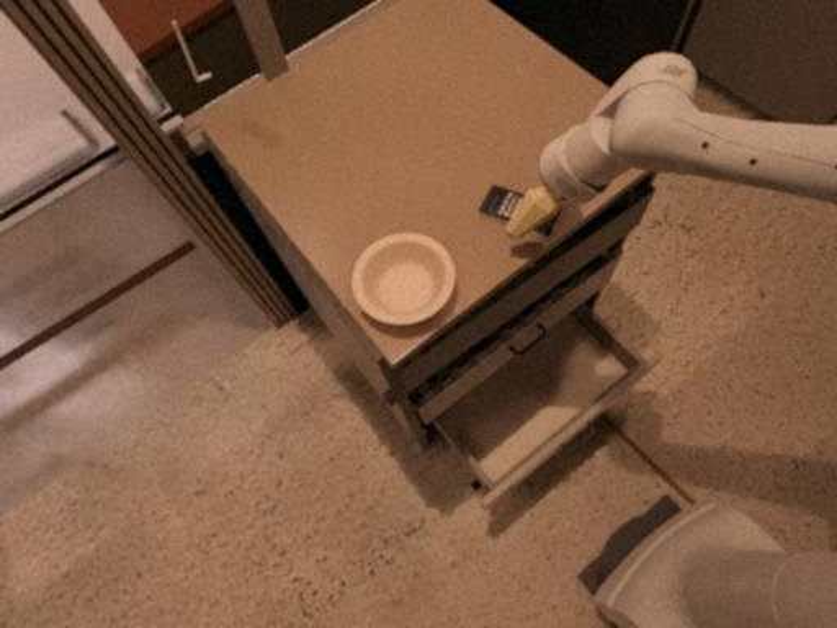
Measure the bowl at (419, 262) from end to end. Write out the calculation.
Physical span ≈ 15.8 cm
Edge pixels: (351, 278), (454, 278)
Apparent span = 454 − 351 = 103 px
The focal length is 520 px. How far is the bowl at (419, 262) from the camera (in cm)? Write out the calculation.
Distance = focal length × physical span / apparent span = 520 × 15.8 / 103 = 79.8 cm
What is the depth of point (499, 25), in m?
1.076
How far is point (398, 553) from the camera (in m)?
1.488
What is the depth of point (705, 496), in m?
1.470
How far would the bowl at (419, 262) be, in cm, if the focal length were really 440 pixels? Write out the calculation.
Distance = focal length × physical span / apparent span = 440 × 15.8 / 103 = 67.5 cm
